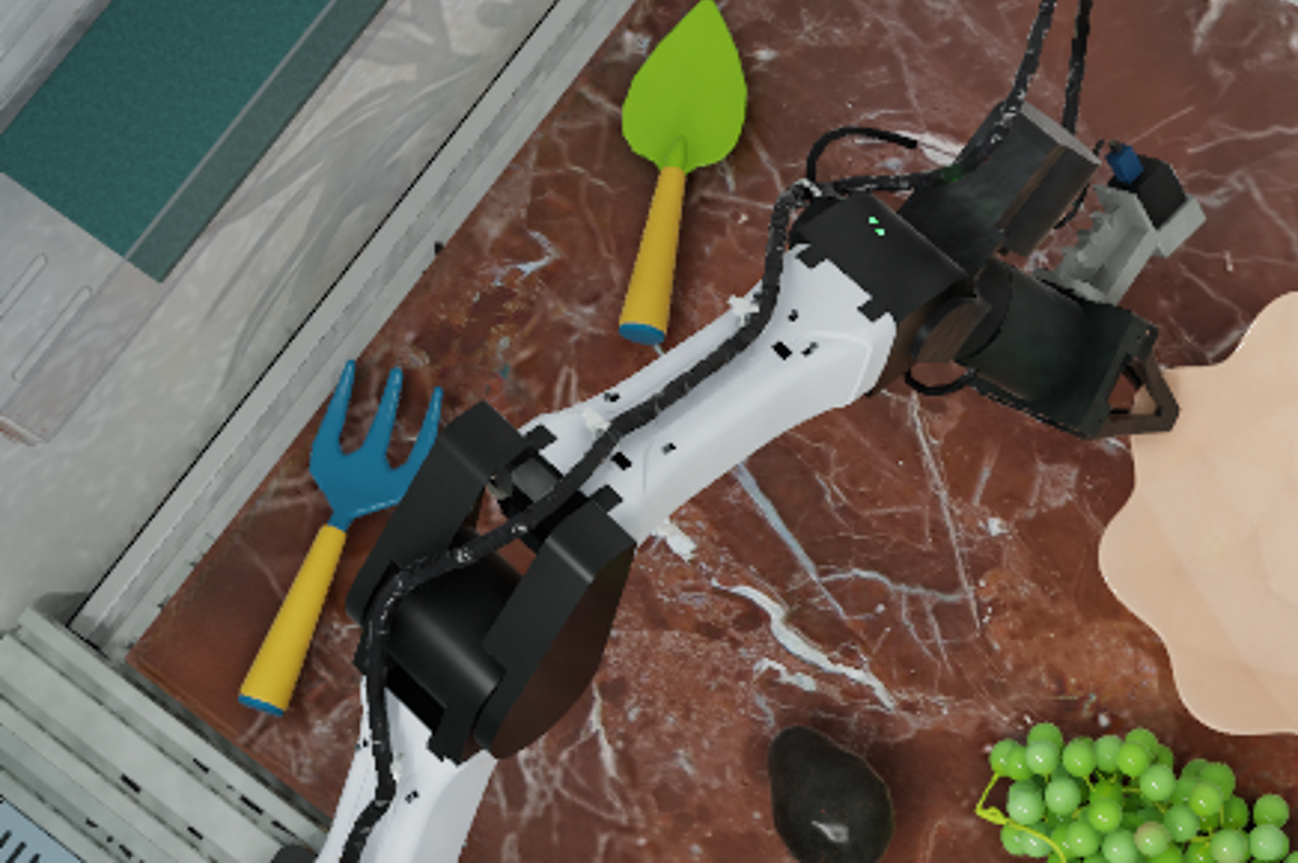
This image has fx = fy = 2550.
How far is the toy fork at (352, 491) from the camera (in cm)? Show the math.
Real size ≈ 20.4 cm
Edges: (263, 710), (401, 373)
Size in the image = √((401 − 263)² + (710 − 373)²) = 364 px
Distance = focal length × real size ÷ size in the image = 2550 × 20.4 ÷ 364 = 142.9 cm
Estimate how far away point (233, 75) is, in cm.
117.6
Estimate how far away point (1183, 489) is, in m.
1.376
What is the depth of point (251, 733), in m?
1.427
